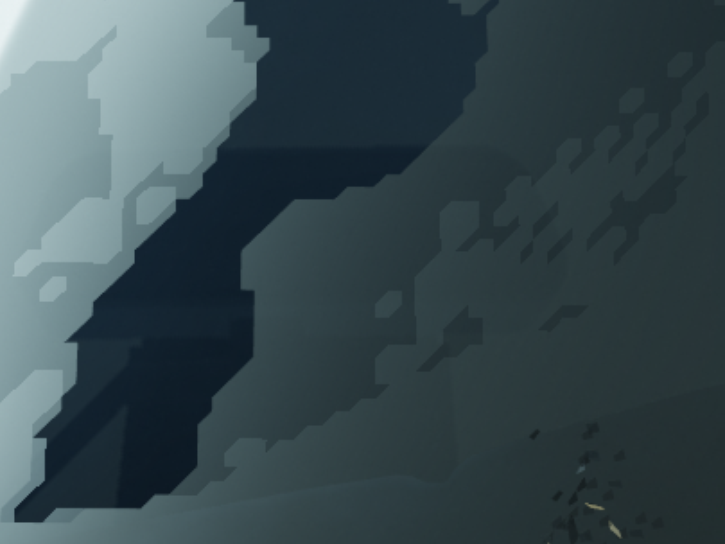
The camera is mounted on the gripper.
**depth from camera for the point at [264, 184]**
From where the picture was taken, the point at [264, 184] is about 10.7 cm away.

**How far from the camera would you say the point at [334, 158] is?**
From where the picture was taken, the point at [334, 158] is about 10.7 cm away.

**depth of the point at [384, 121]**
From the lens, the point at [384, 121] is about 10.8 cm away.

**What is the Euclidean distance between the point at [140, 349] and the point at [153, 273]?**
Measured point to point, the point at [140, 349] and the point at [153, 273] are 0.6 cm apart.

